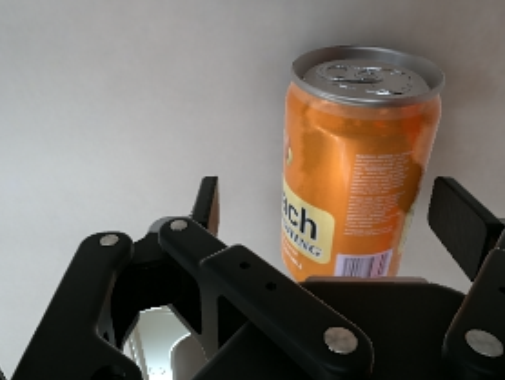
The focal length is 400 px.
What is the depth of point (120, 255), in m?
0.103
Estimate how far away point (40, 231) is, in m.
0.233
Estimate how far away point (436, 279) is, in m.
0.244
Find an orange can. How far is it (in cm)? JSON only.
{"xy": [367, 106], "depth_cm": 12.1}
